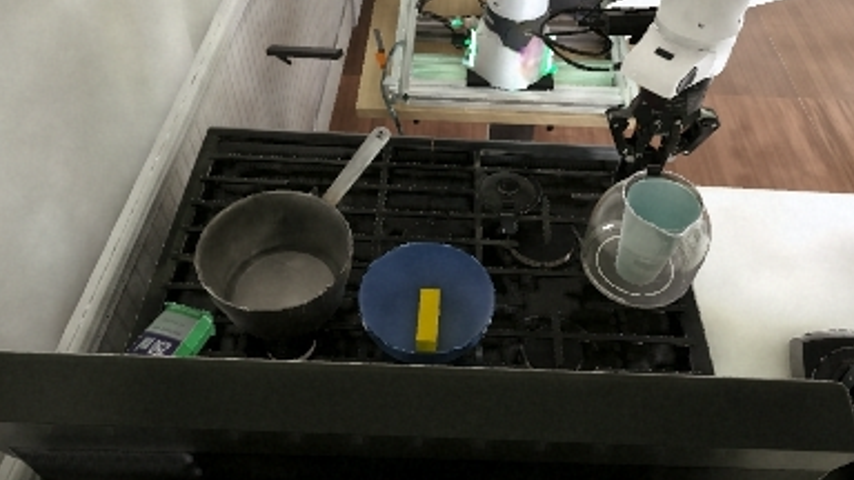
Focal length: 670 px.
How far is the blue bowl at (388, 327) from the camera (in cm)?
84.6
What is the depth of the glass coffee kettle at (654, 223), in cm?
84.2
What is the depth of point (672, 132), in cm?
80.4
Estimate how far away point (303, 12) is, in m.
2.075
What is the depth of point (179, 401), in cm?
54.0
